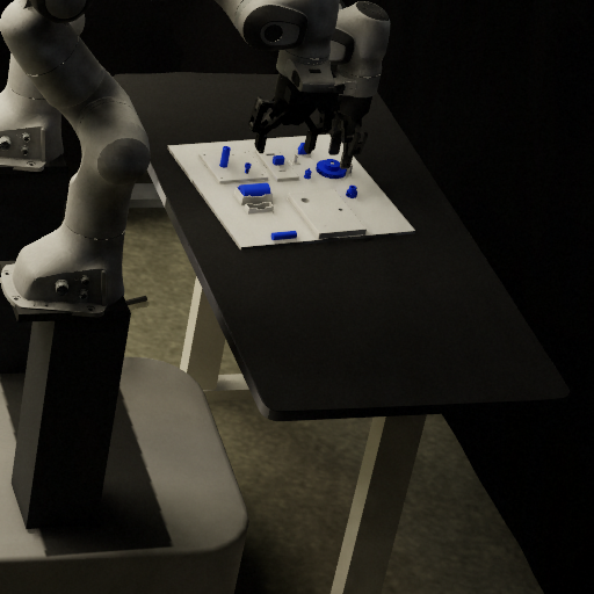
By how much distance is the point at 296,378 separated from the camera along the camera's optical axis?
3899 millimetres

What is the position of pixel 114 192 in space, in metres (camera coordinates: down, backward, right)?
(-0.182, -3.818, -0.317)

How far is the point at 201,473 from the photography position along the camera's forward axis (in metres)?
4.44

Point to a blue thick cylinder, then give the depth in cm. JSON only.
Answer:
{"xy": [255, 192], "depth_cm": 435.2}

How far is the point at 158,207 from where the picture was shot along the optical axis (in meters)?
5.87

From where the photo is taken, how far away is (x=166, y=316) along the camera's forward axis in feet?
17.88

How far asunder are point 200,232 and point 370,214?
0.37 metres

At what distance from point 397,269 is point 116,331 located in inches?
23.55

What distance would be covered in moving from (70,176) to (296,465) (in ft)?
3.41

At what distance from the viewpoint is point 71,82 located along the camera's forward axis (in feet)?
12.10

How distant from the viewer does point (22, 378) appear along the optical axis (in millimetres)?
4604

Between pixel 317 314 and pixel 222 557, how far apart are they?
1.783 ft

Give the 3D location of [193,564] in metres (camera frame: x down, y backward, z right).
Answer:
(0.516, -4.250, -0.200)

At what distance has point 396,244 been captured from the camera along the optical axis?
14.252ft

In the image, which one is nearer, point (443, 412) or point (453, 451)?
point (443, 412)

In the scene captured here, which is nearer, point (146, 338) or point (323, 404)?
point (323, 404)

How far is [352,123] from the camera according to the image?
4403 millimetres

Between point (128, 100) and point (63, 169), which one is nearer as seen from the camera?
point (128, 100)
